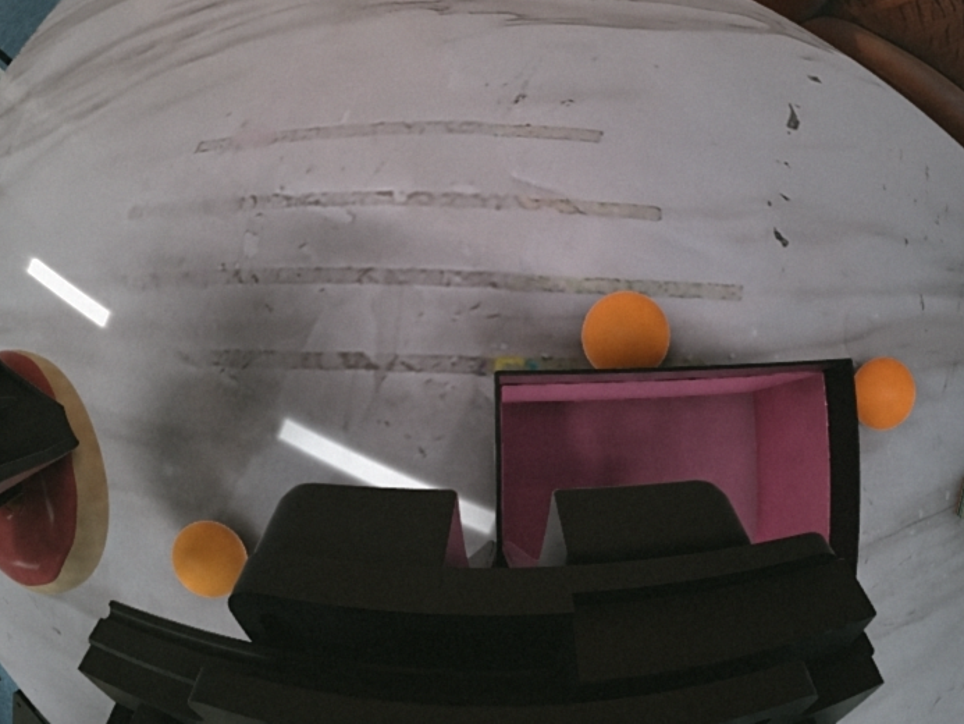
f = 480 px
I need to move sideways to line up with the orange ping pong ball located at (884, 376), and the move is 199 millimetres right.
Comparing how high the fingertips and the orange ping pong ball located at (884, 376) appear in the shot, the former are lower.
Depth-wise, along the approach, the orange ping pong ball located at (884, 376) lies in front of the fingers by 55 millimetres.
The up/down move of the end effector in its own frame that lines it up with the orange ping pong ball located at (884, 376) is 31 millimetres up.
